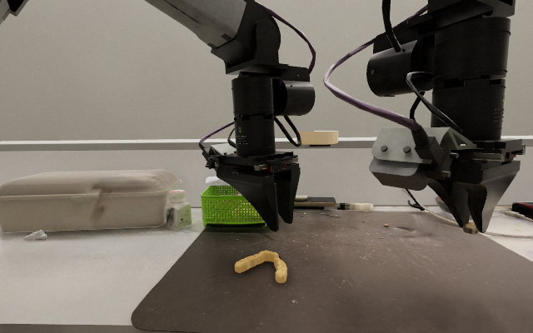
true width of the small white bottle seen at (175, 212) (centimeters) ... 4.8
the small white bottle seen at (175, 212) depth (centimeters) ... 51.8
